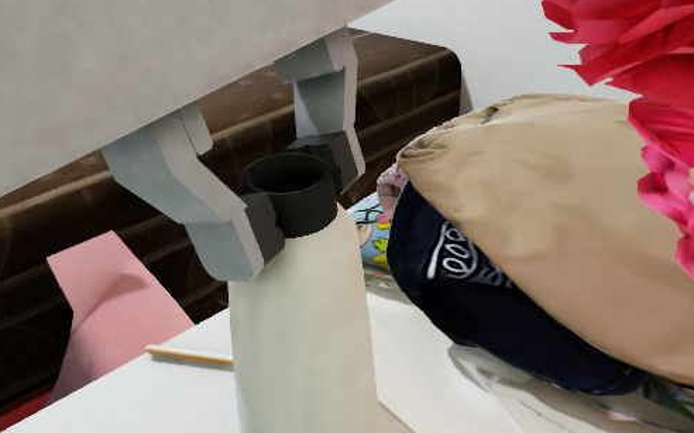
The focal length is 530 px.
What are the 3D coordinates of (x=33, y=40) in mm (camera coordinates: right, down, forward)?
(-48, -27, 76)

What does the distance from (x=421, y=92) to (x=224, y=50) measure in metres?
1.29

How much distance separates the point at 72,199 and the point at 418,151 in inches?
30.07

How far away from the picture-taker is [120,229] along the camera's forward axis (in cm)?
94.4

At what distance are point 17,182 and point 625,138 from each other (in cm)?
32.9

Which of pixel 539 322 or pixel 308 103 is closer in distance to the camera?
pixel 308 103

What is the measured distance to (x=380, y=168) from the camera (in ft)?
4.48

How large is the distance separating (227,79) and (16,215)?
89.1 cm

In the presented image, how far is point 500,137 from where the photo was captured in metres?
0.32

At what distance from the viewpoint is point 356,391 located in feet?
0.56

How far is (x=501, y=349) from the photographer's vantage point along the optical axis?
277 mm

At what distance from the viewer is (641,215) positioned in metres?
0.27

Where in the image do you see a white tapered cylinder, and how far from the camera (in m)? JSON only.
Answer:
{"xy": [309, 347], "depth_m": 0.153}

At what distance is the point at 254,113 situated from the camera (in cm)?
111.8

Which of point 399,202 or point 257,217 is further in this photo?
point 399,202

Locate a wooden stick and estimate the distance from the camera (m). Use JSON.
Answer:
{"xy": [164, 351], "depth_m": 0.312}

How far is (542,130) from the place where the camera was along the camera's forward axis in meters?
0.33

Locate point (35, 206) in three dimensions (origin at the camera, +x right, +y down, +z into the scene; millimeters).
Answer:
(-524, -17, 852)

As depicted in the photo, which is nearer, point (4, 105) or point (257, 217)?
point (4, 105)
